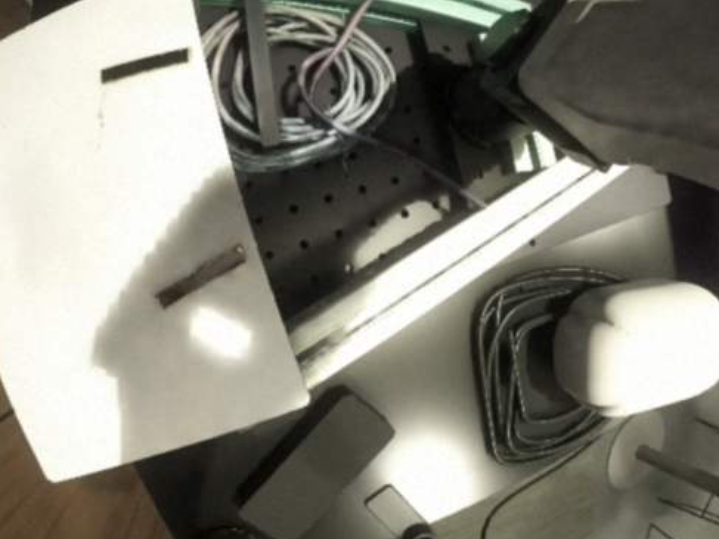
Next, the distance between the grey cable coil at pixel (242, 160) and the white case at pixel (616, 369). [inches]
11.7 in.
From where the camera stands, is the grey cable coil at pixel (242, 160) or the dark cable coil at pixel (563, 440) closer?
The grey cable coil.
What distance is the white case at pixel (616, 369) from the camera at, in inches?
10.6 in.
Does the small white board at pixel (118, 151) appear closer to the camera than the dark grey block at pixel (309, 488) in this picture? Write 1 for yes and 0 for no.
1
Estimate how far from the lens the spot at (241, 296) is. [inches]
9.6 in.
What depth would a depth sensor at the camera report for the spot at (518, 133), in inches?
10.5 in.
